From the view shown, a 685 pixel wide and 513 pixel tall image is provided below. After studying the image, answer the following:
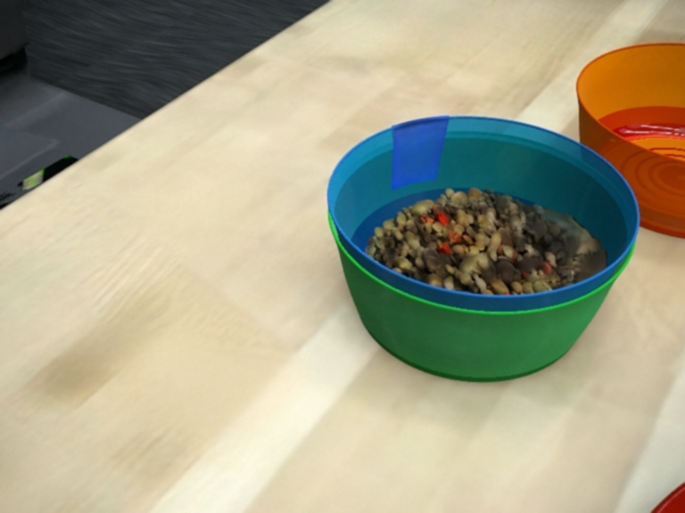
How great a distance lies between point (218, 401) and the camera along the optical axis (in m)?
0.33

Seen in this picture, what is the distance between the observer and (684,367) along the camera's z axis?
1.131 ft

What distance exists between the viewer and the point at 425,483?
30.2 cm

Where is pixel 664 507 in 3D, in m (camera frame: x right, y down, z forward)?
(0.097, 0.075, 0.264)

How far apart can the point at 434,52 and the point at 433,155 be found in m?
0.19

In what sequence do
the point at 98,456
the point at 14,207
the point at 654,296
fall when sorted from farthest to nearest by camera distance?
the point at 14,207 > the point at 654,296 > the point at 98,456

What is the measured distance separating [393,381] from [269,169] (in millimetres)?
157

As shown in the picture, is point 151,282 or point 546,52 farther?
point 546,52

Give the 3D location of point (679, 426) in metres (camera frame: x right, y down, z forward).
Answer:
(0.123, 0.062, 0.322)

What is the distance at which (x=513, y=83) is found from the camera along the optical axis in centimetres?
52.3

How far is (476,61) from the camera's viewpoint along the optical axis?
1.789 ft

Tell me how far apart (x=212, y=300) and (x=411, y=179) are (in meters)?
0.10

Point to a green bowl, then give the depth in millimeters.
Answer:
(548, 338), 317 millimeters

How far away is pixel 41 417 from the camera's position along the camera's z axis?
12.75 inches

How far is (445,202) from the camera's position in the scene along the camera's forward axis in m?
0.39

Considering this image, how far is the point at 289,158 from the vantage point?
0.46 metres

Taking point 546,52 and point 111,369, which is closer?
point 111,369

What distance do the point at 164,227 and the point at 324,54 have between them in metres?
0.19
